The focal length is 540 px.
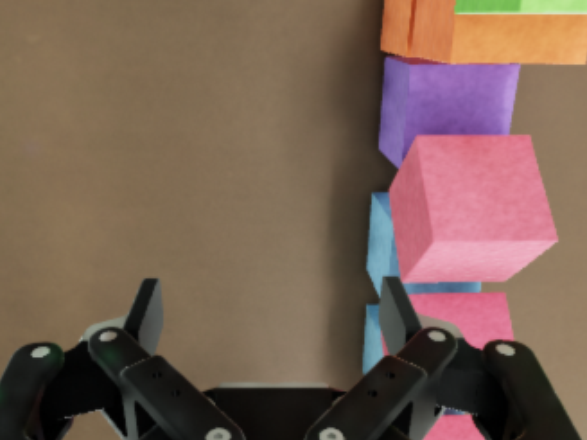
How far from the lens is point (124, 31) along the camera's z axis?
13.54 inches

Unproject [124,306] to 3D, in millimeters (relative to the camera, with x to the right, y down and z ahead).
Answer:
(-131, 67, 412)

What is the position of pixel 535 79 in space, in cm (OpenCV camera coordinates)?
(16.2, -9.4, 37.6)

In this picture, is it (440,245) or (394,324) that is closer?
(394,324)

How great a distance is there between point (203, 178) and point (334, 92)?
0.355 ft

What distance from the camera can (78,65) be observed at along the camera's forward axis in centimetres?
34.9

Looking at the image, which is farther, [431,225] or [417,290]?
[417,290]

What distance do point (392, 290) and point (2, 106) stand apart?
0.297 meters

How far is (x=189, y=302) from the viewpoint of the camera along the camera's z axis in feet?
1.363

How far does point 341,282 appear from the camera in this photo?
16.51 inches

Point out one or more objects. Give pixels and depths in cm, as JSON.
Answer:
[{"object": "orange block", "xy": [456, 33], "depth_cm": 24.1}, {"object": "pink block", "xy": [499, 223], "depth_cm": 27.2}]

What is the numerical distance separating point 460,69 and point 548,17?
0.068m

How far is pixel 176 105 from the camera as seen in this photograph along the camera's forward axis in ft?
1.190

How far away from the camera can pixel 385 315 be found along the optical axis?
0.202 meters

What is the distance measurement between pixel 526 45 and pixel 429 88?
70mm

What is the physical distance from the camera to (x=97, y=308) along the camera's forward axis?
1.349ft

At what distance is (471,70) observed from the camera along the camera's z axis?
30.9 cm
